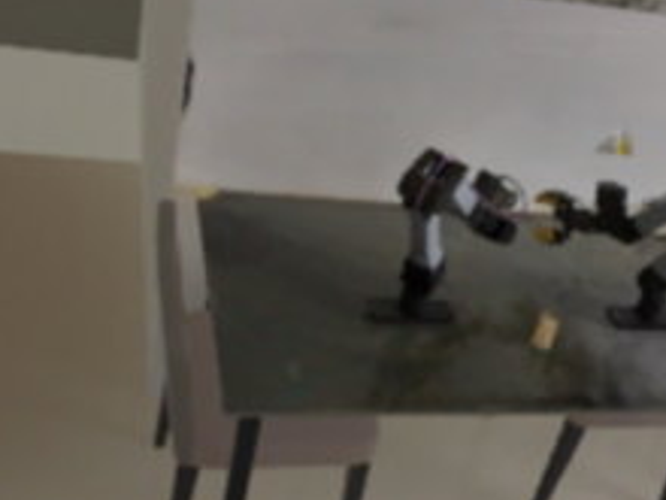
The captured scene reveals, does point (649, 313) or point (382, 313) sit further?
point (649, 313)

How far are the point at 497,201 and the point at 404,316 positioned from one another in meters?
0.375

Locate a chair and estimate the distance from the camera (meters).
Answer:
(186, 383), 1.971 meters

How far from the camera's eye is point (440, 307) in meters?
2.148

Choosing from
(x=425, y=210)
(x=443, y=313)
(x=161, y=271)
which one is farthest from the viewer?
(x=443, y=313)

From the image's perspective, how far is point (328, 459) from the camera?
2162mm

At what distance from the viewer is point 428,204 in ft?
6.040

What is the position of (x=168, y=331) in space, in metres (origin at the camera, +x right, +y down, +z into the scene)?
(-0.320, 0.159, 1.888)

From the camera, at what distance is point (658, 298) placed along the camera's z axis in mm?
2216

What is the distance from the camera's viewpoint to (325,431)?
7.081 ft

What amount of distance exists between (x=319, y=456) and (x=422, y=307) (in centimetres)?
41.0

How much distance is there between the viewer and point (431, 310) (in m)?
2.132

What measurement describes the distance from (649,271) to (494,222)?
392 millimetres

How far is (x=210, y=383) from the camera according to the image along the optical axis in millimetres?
2224

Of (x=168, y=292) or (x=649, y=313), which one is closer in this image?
(x=168, y=292)

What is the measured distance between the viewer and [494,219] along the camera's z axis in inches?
86.66

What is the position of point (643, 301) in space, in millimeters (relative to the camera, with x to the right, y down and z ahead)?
(755, 126, 2242)

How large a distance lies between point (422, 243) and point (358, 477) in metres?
0.624
